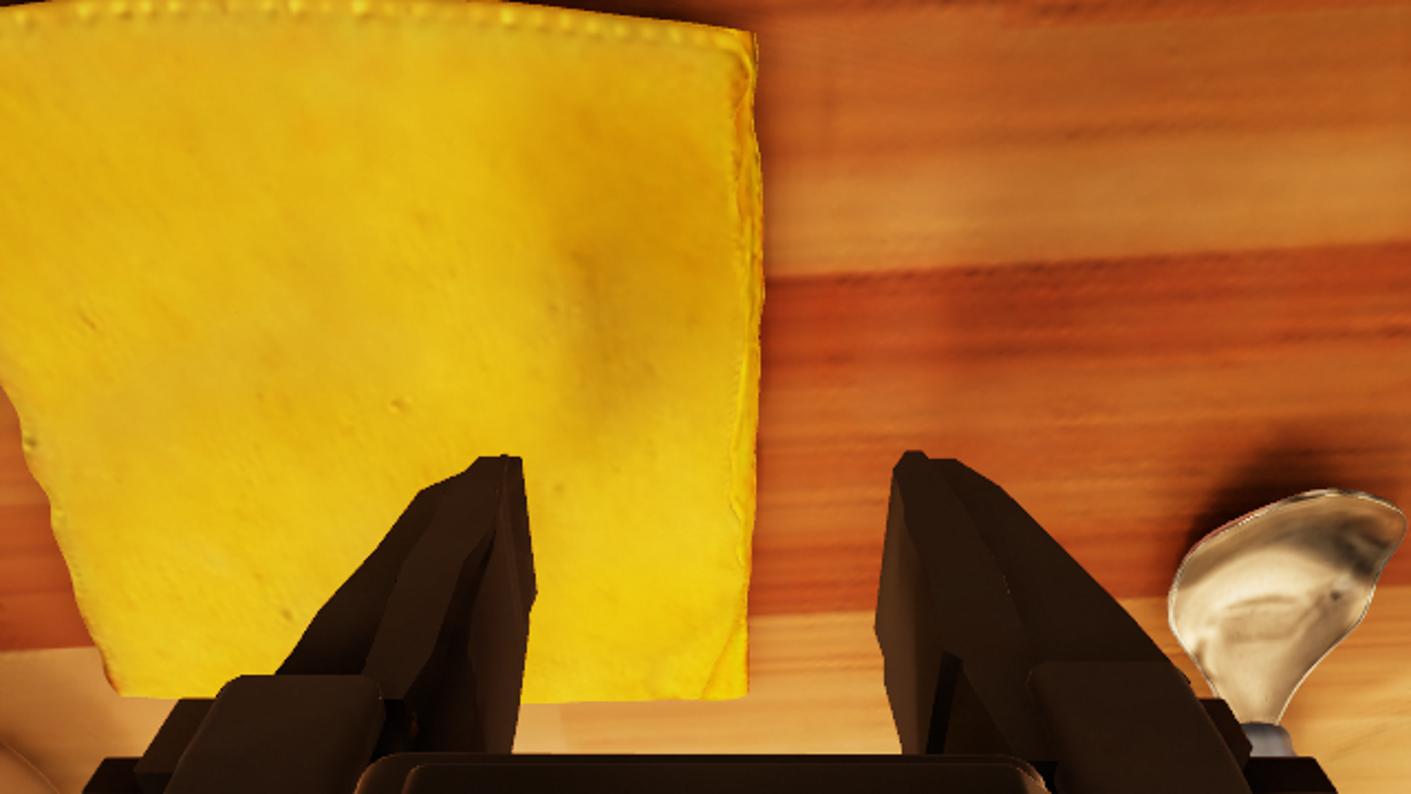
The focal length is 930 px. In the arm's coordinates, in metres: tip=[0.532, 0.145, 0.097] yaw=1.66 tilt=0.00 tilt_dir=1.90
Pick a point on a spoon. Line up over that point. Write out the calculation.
Spoon: at (1284, 574)
Spot straight below the gripper: (702, 438)
Gap right in the picture ~ 0.091 m
Gap up in the picture ~ -0.028 m
Picture right, in the arm's axes = (cos(yaw), sin(yaw)) = (cos(1.66), sin(1.66)) = (-0.089, 0.996)
Picture up, in the arm's axes = (-sin(yaw), cos(yaw)) = (-0.996, -0.089)
Move = gap right * picture right + gap up * picture up = 0.091 * (-0.089, 0.996) + (-0.028) * (-0.996, -0.089) = (0.020, 0.093) m
New position = tip + move = (0.532, 0.145) + (0.020, 0.093) = (0.552, 0.238) m
Length of the move = sqrt(0.020**2 + 0.093**2) = 0.095 m
Already lined up (within 0.02 m)? 0.095 >= 0.02, so no
